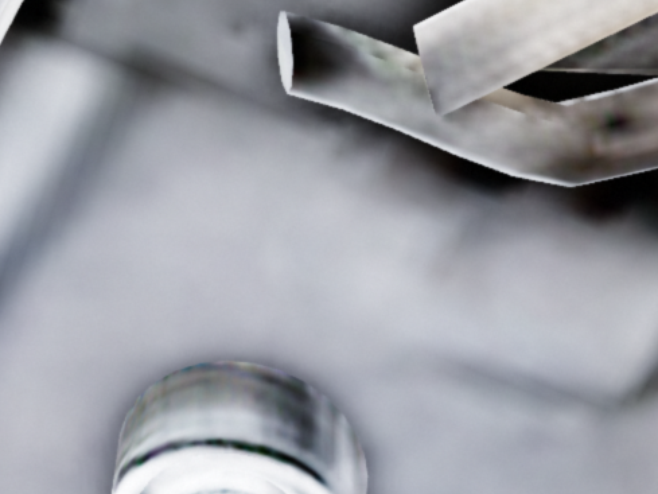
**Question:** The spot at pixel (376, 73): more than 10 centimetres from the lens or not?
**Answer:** no

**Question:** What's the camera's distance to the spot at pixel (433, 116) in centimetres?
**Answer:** It's roughly 7.3 centimetres from the lens.

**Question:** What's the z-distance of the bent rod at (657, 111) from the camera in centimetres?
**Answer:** It's about 7.0 centimetres away.

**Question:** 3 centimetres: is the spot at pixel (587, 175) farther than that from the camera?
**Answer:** yes

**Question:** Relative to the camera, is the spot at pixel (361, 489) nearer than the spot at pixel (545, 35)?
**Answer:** no

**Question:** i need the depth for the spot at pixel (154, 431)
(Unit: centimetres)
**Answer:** Around 8.6 centimetres.

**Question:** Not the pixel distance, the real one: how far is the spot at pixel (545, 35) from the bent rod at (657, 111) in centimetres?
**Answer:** Roughly 1.4 centimetres in a straight line.

